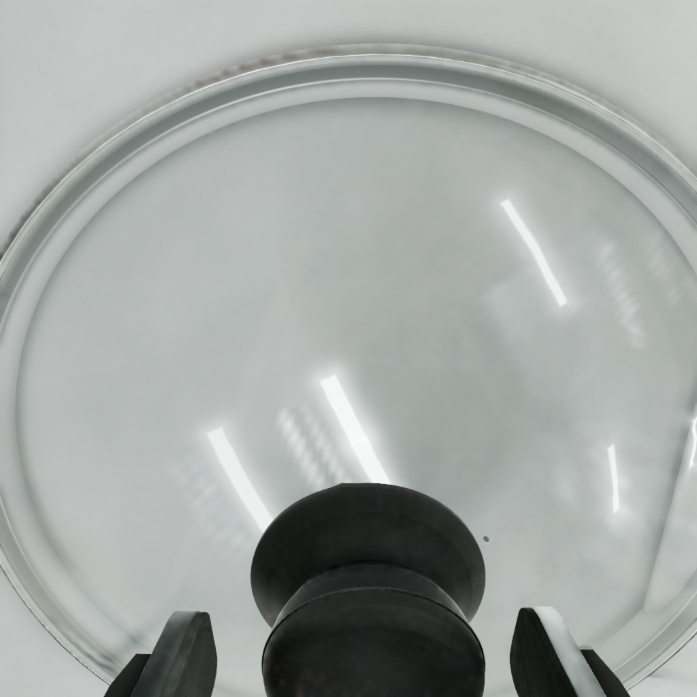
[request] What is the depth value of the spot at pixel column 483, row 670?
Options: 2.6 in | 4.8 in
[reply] 2.6 in
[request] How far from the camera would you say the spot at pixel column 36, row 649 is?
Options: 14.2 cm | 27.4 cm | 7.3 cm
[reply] 14.2 cm
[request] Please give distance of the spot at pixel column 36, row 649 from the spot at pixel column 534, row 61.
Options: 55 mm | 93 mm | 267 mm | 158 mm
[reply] 267 mm
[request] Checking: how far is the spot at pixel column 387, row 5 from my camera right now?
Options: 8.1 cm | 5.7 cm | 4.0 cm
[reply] 8.1 cm
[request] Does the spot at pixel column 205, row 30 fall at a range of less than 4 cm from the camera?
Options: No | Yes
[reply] No
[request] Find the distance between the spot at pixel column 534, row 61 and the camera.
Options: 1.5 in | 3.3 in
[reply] 3.3 in
